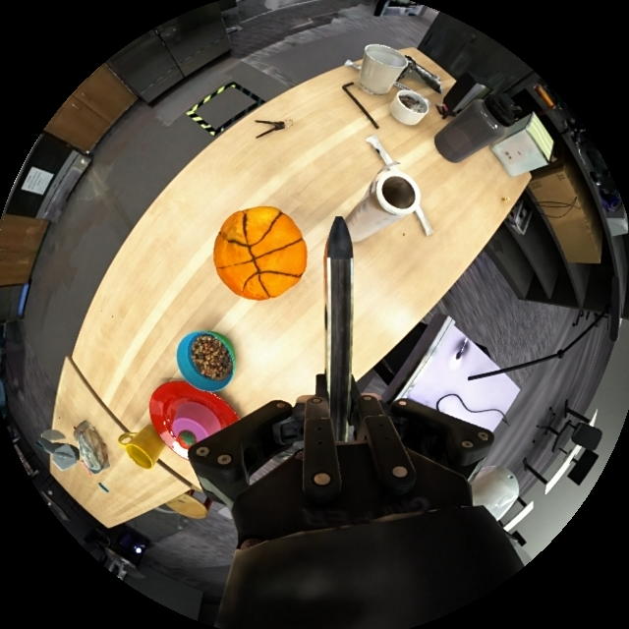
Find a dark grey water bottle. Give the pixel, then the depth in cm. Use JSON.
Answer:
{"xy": [463, 131], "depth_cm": 27.7}

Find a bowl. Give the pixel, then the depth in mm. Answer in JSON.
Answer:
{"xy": [182, 362], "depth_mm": 386}

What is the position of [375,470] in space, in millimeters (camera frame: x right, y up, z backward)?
(22, -55, -64)

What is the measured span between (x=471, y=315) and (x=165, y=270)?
191.3cm

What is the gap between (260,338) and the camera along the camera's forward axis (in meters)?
0.431

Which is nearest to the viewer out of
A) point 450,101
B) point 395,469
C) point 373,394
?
point 395,469

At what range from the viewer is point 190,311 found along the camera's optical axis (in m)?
0.412

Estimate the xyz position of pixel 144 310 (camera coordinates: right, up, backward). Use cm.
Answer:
(-37.5, 1.0, -40.3)

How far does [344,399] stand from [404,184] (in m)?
0.234

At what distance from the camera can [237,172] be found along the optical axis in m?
0.372

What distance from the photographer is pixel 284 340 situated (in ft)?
1.427

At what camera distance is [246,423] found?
9.1 centimetres

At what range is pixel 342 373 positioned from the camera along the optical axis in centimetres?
13.0

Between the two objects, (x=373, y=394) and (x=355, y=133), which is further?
(x=355, y=133)

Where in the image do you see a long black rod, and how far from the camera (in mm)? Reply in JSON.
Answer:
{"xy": [342, 311], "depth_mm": 125}

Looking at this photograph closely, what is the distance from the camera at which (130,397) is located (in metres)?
0.434

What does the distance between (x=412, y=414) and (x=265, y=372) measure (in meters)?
0.383

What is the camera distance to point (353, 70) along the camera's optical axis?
0.331m

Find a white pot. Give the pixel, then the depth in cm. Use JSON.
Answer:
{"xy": [405, 113], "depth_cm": 32.9}

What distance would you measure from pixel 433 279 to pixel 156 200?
62.8cm

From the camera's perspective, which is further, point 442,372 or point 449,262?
point 442,372

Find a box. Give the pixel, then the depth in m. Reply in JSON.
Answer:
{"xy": [512, 156], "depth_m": 0.338}

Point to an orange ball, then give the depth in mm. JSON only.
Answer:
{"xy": [272, 261], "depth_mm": 279}
